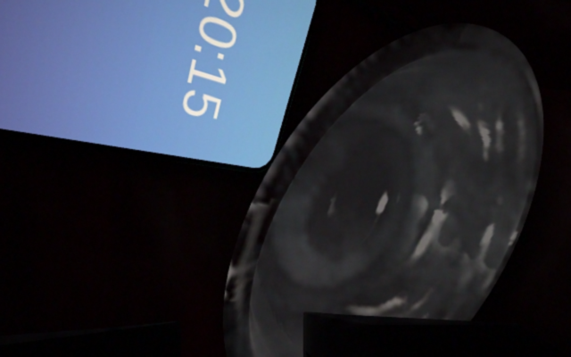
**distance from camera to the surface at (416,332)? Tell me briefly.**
The depth is 3.4 centimetres.

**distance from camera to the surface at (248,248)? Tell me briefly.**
The depth is 9.1 centimetres.

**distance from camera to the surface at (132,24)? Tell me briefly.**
The depth is 9.4 centimetres.

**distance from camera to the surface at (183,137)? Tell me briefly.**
The depth is 11.2 centimetres.

